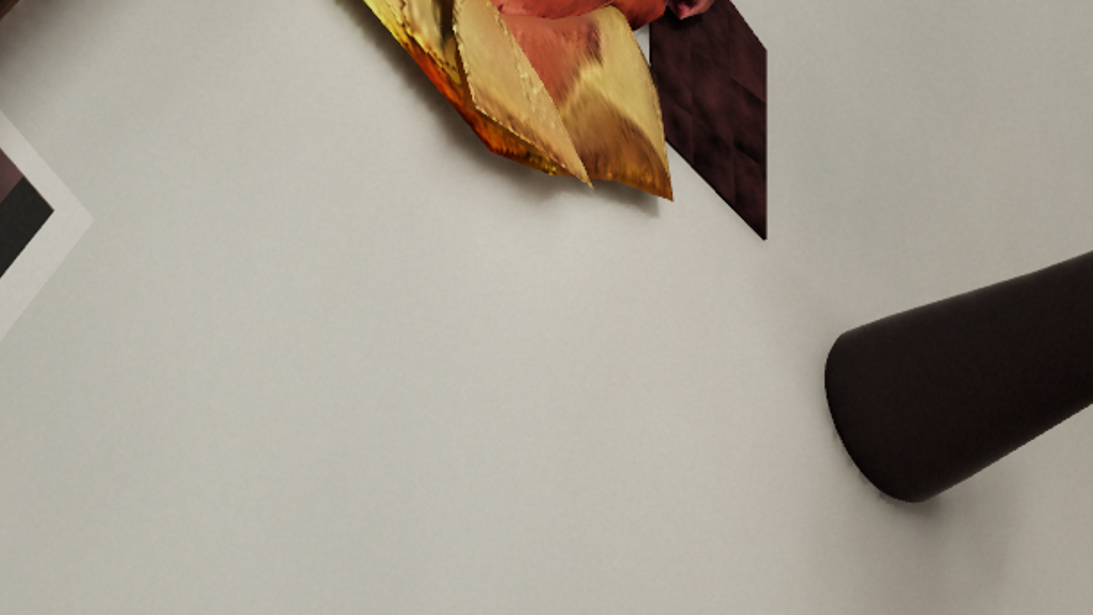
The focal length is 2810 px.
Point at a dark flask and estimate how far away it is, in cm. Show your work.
Pixel: (1054, 338)
Edge pixels: (971, 290), (1042, 433)
Apparent size = √((1042 − 971)² + (433 − 290)²) = 160 px
True size ≈ 7.3 cm
Distance = focal length × true size ÷ apparent size = 2810 × 7.3 ÷ 160 = 128.2 cm
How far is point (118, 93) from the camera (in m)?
1.064
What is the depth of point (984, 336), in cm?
130.0
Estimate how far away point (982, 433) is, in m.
1.308
